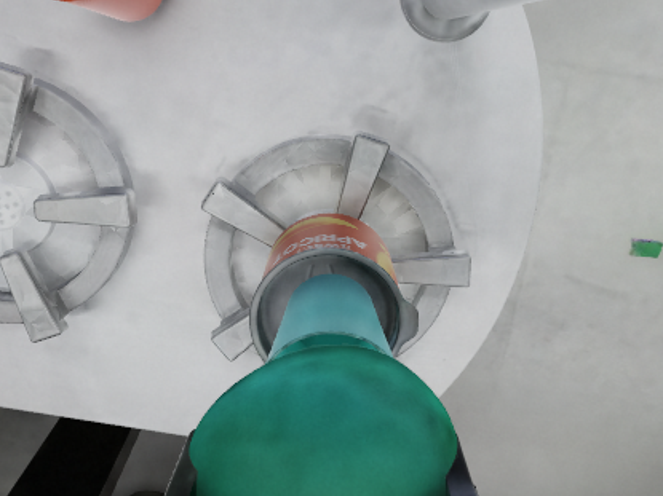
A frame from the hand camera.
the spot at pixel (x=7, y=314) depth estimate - 13.5 in.
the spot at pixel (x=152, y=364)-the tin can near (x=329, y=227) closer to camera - The tin can near (x=329, y=227).
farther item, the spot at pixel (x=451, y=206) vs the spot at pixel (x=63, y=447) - The spot at pixel (x=63, y=447).
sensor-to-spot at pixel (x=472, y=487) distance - 6.0 in.
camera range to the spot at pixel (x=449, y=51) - 12.3 in.
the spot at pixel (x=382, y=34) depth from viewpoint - 12.2 in.
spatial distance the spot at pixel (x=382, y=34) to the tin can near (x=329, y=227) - 4.0 in.
